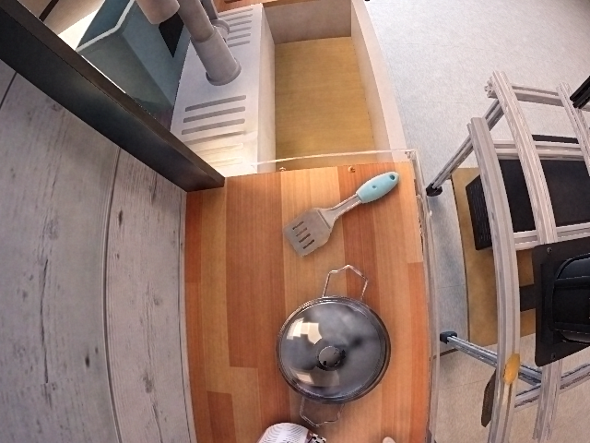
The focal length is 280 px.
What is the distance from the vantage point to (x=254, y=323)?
0.261 m

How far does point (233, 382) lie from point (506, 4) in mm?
1948

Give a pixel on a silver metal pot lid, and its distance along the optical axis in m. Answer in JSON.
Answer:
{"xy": [324, 341], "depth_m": 0.206}

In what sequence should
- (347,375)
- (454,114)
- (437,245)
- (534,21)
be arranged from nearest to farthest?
(347,375) → (437,245) → (454,114) → (534,21)

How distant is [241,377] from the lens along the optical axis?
250 mm

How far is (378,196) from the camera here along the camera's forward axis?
0.258 m

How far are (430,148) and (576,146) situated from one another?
0.563m

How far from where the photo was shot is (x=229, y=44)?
1.153 feet

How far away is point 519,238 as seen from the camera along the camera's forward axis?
0.260 m

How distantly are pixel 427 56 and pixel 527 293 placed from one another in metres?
0.902

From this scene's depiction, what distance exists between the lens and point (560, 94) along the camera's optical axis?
275mm

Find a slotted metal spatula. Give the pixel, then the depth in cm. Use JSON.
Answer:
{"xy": [324, 221], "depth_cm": 25.4}

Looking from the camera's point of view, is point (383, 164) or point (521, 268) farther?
point (521, 268)

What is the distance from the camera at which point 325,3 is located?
37.4 cm

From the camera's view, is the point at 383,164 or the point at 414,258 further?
the point at 383,164

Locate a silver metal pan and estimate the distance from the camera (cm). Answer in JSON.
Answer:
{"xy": [352, 399], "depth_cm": 20.4}

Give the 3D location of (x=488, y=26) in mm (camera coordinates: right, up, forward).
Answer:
(911, 920, 897)

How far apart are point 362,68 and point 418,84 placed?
24.95 inches

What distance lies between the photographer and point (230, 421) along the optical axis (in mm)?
240

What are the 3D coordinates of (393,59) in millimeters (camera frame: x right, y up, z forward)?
(369, 609, 907)
